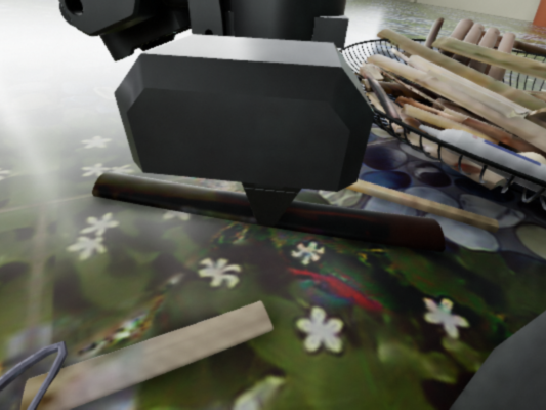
[request] I want to know how far the green bamboo strip at 500,58 is from the camera.
(A) 0.367 meters
(B) 0.744 meters
(C) 0.522 meters
(D) 1.059 meters
[reply] A
[request] Determine the additional camera distance of the large pale bamboo slat at 533,132 over the point at 155,373.
(A) 0.125 meters
(B) 0.059 meters
[reply] A
[request] Can you tell how far the dark bamboo strip at 312,215 is from the camera?
(A) 0.188 meters
(B) 0.114 meters
[reply] A
[request] Checking: how far is the point at 242,25 from my camera right now?
(A) 0.068 meters
(B) 0.110 meters
[reply] B
[request] Estimate the camera's range to the black wire basket at 462,152.
(A) 0.158 meters
(B) 0.344 meters
[reply] A
[request] Could you check which is nearer to the camera, the point at 379,241 or the point at 179,137?
(A) the point at 179,137
(B) the point at 379,241
[reply] A
[request] How much distance separates the camera from the point at 397,230?
(A) 0.068 meters
(B) 0.042 meters
(C) 0.113 meters
(D) 0.186 meters
[reply] D
[request] Where along the depth axis is the point at 244,162, counting from the camera?
(A) 0.010 meters
(B) 0.069 meters
(C) 0.019 meters
(D) 0.036 meters
[reply] B
